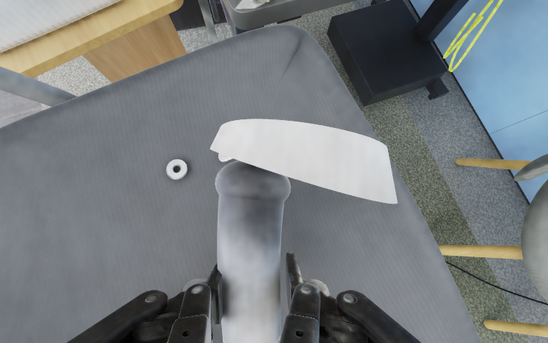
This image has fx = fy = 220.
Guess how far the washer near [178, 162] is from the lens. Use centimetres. 21.0
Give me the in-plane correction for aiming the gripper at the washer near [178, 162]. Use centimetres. 8.1 to the left / 6.4 up
